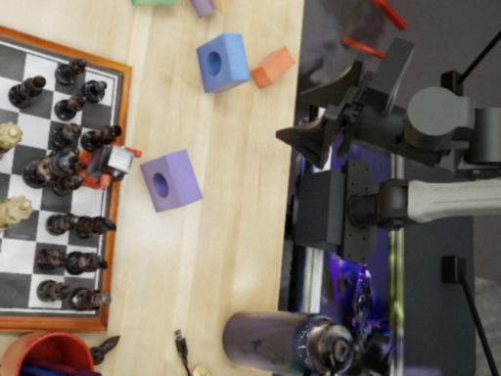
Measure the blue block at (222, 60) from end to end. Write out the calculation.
Physical span ≈ 8.5 cm
Edges: (218, 36), (228, 90)
Span in pixels = √((228 − 218)² + (90 − 36)²) = 55 px
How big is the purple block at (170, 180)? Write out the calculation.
Physical span ≈ 7.5 cm
Edges: (162, 156), (180, 207)
Span in pixels = √((180 − 162)² + (207 − 156)²) = 54 px
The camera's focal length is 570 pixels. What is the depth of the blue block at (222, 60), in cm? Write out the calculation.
Distance = focal length × physical span ÷ span in pixels = 570 × 8.5 ÷ 55 = 88.1 cm
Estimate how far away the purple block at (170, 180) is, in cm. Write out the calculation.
Distance = focal length × physical span ÷ span in pixels = 570 × 7.5 ÷ 54 = 79.2 cm
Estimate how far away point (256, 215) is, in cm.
95.3
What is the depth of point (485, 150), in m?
0.65
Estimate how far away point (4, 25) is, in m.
0.73
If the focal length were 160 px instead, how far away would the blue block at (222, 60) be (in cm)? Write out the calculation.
Distance = focal length × physical span ÷ span in pixels = 160 × 8.5 ÷ 55 = 24.7 cm
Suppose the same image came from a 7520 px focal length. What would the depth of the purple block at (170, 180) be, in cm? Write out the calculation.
Distance = focal length × physical span ÷ span in pixels = 7520 × 7.5 ÷ 54 = 1044.4 cm
